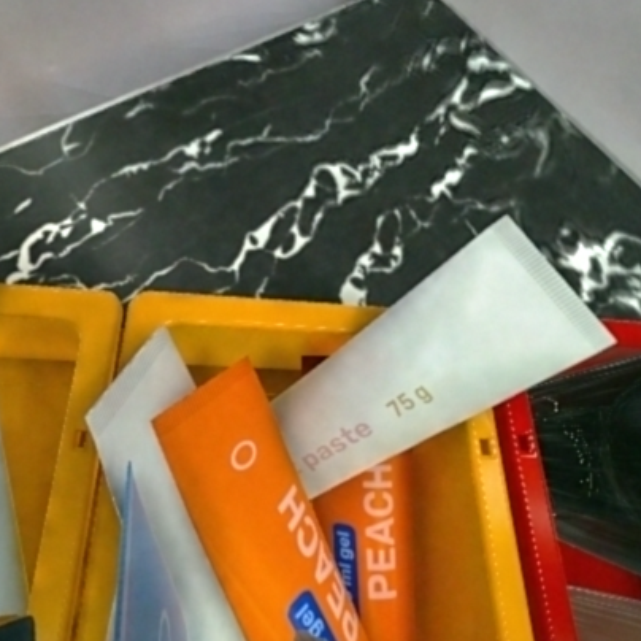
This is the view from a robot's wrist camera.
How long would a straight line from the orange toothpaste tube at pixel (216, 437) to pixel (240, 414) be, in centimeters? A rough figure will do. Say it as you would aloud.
One centimetre.
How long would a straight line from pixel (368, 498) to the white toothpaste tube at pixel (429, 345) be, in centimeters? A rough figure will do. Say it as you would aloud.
Seven centimetres.
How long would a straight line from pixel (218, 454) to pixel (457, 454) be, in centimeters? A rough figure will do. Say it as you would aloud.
Eight centimetres.
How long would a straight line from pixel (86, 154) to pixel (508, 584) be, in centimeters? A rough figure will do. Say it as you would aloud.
Twenty-five centimetres.
